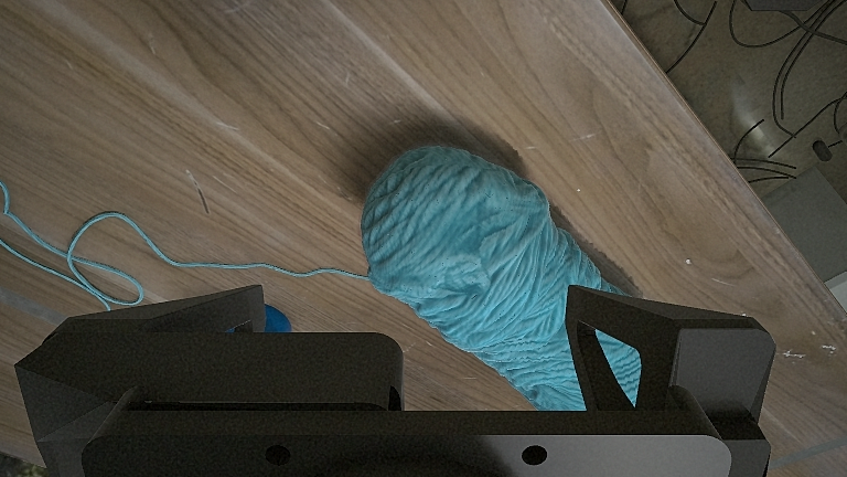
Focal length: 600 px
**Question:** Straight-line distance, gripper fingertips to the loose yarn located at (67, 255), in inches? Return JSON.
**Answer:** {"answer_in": 14.2}

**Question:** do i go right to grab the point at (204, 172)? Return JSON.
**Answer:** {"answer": false}

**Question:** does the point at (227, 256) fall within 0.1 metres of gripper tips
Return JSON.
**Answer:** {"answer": false}

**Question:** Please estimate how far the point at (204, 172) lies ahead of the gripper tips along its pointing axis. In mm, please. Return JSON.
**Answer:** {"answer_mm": 216}

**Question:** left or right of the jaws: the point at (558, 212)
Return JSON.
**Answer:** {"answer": "right"}

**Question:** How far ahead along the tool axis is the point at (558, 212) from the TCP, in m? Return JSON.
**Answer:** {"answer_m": 0.230}

